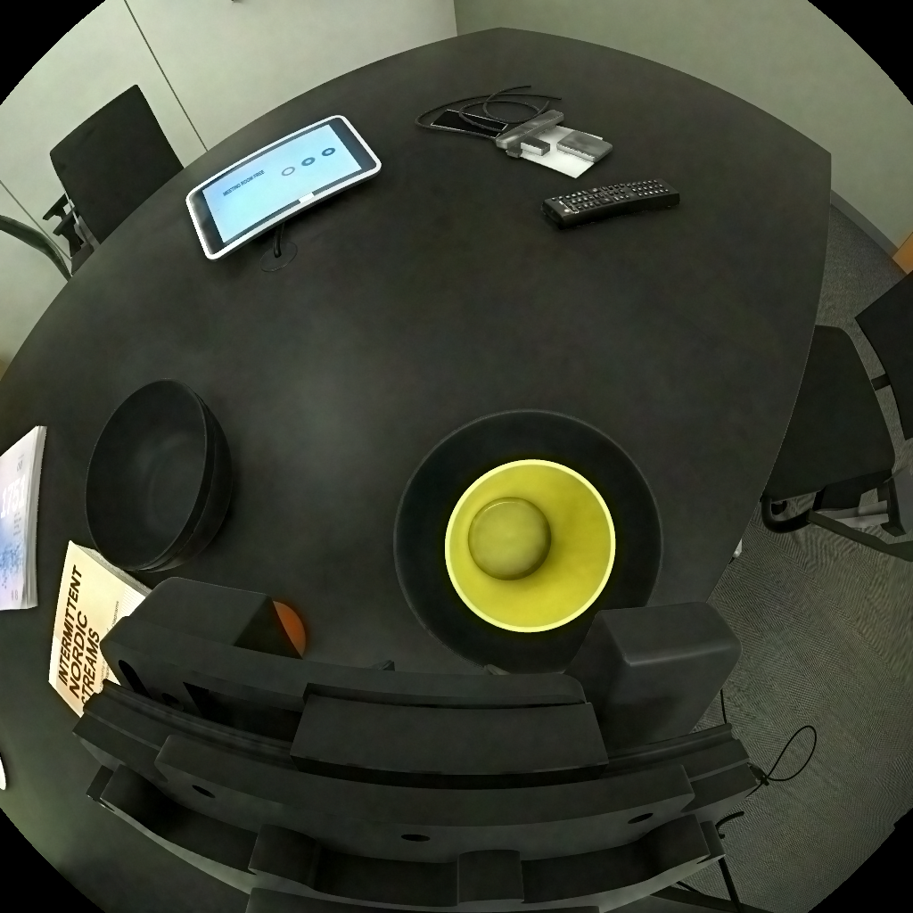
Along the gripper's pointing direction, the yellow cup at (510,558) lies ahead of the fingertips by 4.2 in.
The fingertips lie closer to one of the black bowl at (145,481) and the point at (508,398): the point at (508,398).
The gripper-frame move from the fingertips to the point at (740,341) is 12.3 in to the right, 5.3 in up and 10.0 in forward.
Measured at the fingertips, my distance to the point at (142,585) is 14.0 in.
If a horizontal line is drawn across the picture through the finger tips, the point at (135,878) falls below it.
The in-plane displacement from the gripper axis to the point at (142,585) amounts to 12.4 in to the left and 3.8 in down.
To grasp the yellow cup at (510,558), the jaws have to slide right.
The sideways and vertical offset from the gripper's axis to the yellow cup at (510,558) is 1.6 in to the right and 0.6 in down.
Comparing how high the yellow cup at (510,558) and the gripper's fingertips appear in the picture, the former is higher.
